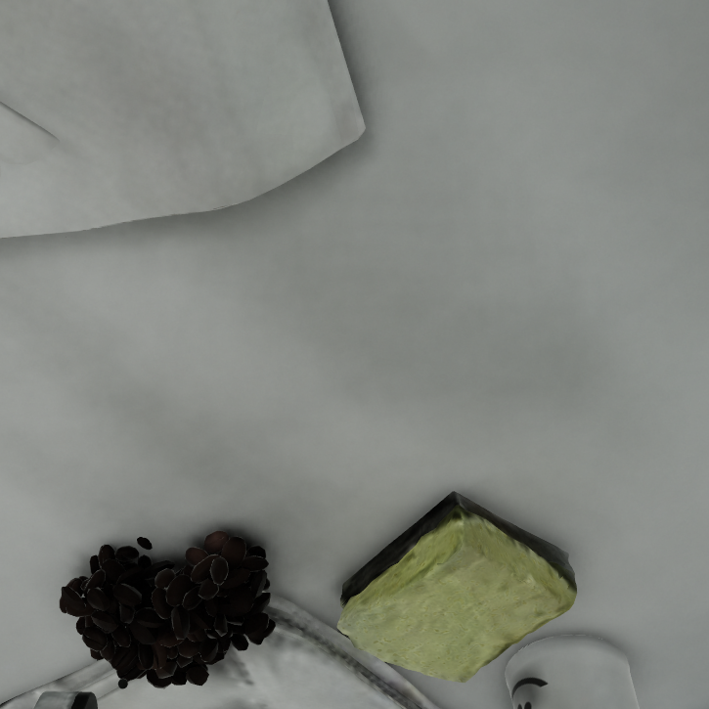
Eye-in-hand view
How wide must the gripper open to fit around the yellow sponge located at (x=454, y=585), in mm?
65
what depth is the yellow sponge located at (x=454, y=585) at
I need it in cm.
24.4
